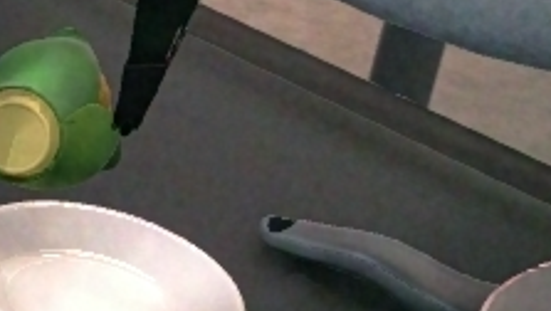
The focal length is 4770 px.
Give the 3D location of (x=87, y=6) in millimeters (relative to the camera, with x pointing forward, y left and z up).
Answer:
(1697, 67, 53)

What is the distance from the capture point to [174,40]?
55.36 inches

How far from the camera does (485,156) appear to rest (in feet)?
5.479

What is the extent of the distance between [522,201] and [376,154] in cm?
5.3

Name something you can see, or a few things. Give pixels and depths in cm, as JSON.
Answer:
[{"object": "toy corn cob", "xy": [63, 92], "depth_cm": 140.7}]

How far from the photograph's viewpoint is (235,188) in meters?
1.609

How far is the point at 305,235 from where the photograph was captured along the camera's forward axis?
5.137 ft

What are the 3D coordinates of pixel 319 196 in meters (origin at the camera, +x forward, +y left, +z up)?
(1.617, -0.015, -0.014)

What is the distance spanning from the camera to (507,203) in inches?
64.59

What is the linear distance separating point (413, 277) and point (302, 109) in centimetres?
13.6

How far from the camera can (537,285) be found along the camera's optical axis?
61.14 inches

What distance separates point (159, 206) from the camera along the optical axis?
5.207ft

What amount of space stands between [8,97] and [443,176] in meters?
0.283

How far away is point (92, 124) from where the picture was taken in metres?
1.415

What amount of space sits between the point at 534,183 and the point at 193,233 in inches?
5.71
